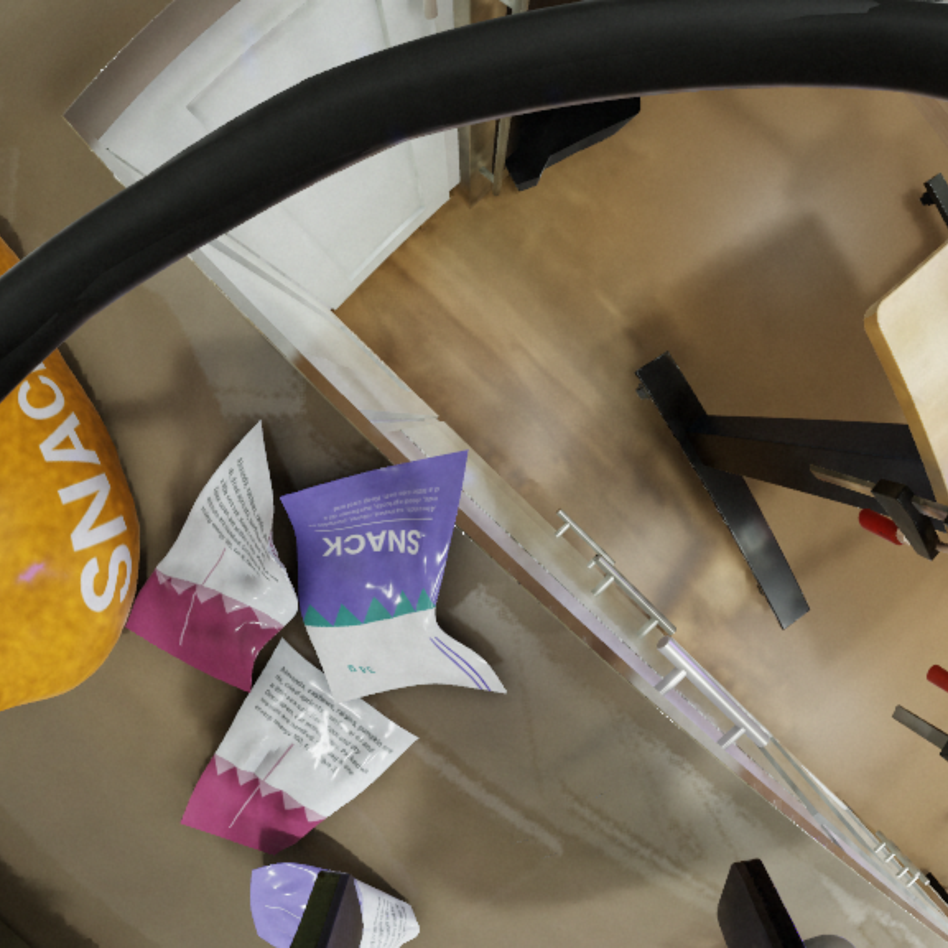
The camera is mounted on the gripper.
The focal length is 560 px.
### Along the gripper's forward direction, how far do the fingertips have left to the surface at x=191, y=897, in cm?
around 11 centimetres

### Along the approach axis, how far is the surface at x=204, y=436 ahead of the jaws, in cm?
around 12 centimetres

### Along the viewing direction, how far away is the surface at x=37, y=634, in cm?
around 14 centimetres

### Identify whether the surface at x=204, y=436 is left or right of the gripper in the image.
left

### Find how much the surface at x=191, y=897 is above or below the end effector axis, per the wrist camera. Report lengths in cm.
down: 19 centimetres

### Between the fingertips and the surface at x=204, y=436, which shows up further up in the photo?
the surface at x=204, y=436

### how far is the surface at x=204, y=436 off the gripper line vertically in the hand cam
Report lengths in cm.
up: 10 centimetres

